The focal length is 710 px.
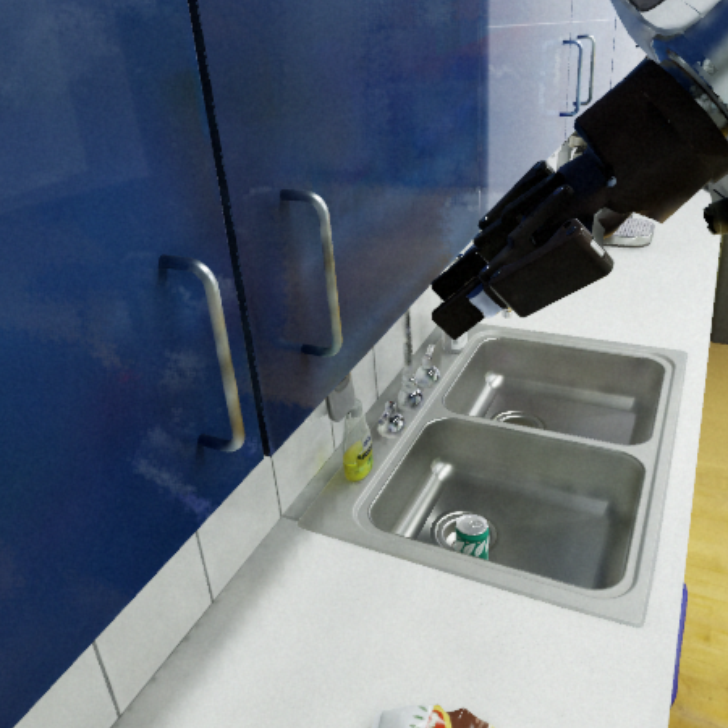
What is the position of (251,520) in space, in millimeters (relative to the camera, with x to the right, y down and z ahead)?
(-183, 250, 1151)

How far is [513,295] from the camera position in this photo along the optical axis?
1.230ft

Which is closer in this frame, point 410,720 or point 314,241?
point 314,241

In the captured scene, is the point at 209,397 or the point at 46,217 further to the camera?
the point at 209,397

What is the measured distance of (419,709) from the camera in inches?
34.12

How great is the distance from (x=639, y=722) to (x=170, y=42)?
918mm

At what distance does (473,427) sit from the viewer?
146.7 cm

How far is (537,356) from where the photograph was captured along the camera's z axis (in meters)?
1.752

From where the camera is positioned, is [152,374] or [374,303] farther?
[374,303]

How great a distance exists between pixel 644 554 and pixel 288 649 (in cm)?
55.5

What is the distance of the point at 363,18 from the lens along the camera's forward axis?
18.02 inches

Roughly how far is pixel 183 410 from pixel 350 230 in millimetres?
195

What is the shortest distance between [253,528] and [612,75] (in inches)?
45.60

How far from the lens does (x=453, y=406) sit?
161.1cm

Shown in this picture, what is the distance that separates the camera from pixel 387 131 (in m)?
0.519

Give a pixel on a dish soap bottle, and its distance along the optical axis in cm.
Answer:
(358,460), 128.1 cm

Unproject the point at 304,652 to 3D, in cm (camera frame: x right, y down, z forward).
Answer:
(-8.3, 39.8, 100.2)

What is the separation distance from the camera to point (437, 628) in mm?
1024
